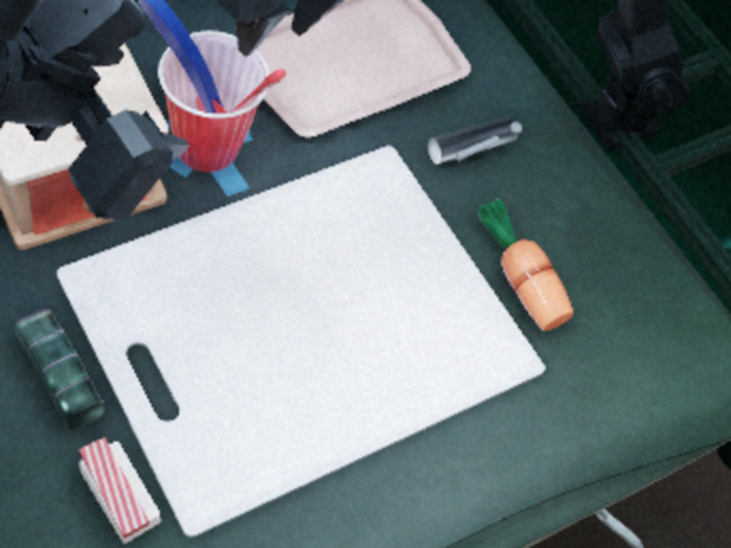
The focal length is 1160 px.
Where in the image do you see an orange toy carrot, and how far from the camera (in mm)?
(555, 308), 1080 mm

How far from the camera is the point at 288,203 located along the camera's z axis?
1122 millimetres

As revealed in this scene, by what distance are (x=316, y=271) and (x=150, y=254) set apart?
156 mm

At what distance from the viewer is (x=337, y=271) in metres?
1.091

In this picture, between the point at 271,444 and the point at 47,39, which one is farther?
the point at 271,444

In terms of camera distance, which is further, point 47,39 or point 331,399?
point 331,399

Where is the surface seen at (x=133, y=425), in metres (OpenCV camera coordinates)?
(-0.197, 0.129, 0.974)

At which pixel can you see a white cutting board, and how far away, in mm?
[254,314], 1052 mm

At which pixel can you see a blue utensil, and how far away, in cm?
(186, 45), 103.8 cm

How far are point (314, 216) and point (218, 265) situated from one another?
0.110 m

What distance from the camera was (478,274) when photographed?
1.119 meters

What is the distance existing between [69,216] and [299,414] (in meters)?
0.278

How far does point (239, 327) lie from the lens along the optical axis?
3.418 ft

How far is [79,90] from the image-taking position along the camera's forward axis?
0.701 meters

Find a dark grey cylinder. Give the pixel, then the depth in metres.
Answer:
(508, 131), 1.193 metres

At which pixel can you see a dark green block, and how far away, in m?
(65, 372), 0.960 m

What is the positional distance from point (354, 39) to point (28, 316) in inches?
18.94

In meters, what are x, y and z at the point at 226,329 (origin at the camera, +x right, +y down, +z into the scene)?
(-0.125, 0.050, 1.038)

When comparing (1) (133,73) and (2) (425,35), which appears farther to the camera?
(2) (425,35)

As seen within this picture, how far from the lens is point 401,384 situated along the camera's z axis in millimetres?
1042

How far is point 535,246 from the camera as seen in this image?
1.110 metres

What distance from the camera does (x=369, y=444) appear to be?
3.299 feet
